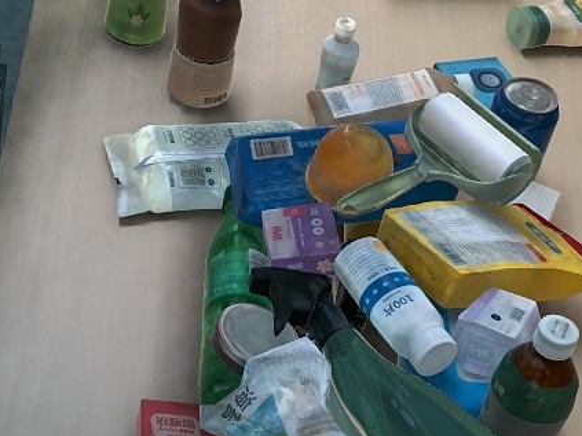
Distance from camera: which is greater, the lint roller located at column 478, row 138 or the spot at column 157, row 80? the spot at column 157, row 80
How far back from the lens is the brown bottle located at column 211, row 58? Round it. roughly 160 centimetres
Could you estimate how far the spot at column 308, row 315 is from the camera? Round it. roughly 135 centimetres
